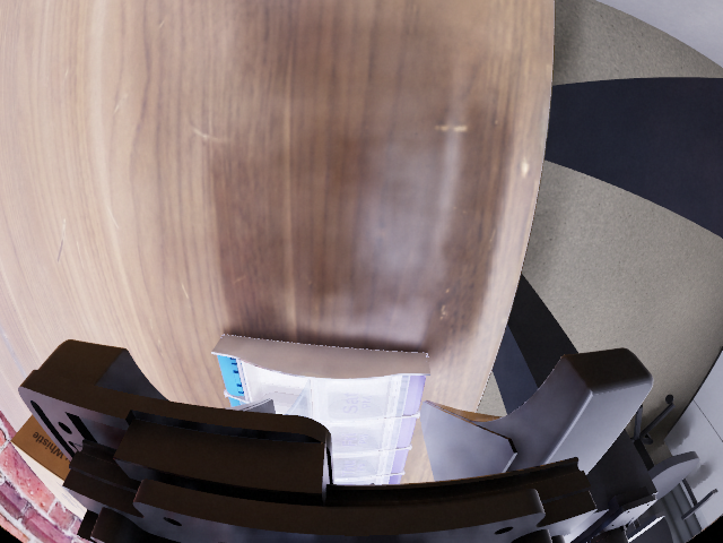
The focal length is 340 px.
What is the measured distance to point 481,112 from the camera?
0.393 ft

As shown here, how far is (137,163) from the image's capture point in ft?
0.448

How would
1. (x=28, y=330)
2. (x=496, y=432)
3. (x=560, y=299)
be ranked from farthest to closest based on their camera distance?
1. (x=560, y=299)
2. (x=28, y=330)
3. (x=496, y=432)

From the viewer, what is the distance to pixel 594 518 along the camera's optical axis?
0.967 ft

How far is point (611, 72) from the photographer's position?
0.749 m

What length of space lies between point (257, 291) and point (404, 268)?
0.241ft

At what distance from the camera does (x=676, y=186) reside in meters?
0.224

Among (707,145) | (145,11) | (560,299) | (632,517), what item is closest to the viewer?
(145,11)

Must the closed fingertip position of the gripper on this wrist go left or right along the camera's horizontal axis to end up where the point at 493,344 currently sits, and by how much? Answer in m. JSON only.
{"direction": "right", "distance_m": 0.077}

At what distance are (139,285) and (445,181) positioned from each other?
6.84 inches

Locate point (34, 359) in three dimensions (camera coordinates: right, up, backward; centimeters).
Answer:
(-33.6, -9.0, -22.2)

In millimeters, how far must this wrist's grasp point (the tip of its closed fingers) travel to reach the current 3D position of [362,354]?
28

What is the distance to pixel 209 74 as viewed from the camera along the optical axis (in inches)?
4.65

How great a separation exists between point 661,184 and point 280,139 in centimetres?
36.8

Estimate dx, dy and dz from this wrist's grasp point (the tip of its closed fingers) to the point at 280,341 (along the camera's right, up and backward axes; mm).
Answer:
(-37, 29, -20)

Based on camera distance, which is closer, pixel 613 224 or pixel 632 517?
pixel 632 517

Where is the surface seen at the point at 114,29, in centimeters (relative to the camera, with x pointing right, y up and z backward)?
(-12.3, 12.0, -10.5)

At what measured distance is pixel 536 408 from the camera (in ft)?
0.199

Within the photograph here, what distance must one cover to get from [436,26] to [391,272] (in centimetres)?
10.8

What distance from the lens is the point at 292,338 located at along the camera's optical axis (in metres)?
0.174

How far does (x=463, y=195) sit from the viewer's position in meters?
0.135

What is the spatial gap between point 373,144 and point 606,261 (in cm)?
128.3

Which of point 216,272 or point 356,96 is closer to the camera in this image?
point 356,96

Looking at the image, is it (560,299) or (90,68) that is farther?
(560,299)

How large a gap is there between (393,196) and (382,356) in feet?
0.262

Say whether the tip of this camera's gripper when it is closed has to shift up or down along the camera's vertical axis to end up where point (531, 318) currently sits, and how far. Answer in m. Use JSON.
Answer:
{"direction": "down", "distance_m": 0.043}

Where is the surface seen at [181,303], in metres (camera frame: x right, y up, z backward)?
(-0.101, -0.018, -0.170)
